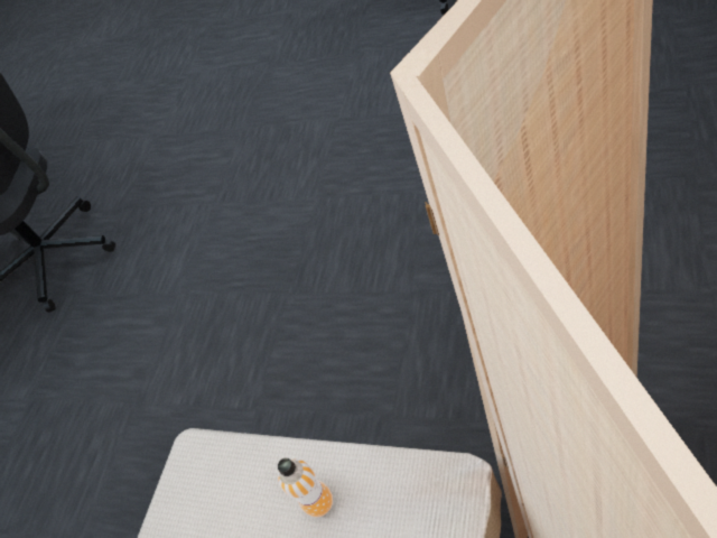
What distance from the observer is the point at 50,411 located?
2703 mm

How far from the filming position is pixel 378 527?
135.9 centimetres

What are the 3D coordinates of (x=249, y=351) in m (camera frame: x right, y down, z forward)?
(-0.411, 0.310, 2.618)

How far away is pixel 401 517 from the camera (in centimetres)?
135.9

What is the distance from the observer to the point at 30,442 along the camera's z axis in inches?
103.96

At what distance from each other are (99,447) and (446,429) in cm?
127.8

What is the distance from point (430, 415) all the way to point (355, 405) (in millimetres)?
263

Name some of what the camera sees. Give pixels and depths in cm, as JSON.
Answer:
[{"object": "orange drink bottle", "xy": [309, 494], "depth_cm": 131.3}]

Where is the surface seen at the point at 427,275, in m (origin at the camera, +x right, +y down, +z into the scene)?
(0.258, 0.023, 2.605)

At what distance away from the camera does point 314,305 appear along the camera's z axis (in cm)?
266.5

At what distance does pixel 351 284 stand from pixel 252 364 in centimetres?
48.1

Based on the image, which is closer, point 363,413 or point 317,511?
point 317,511

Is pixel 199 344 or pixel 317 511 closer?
pixel 317 511

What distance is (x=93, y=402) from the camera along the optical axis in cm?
267.2

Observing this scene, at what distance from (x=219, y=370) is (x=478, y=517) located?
4.888 ft

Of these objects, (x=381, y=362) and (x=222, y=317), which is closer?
(x=381, y=362)

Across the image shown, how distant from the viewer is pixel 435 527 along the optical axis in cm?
133.0

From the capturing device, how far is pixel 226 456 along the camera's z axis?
1545 millimetres
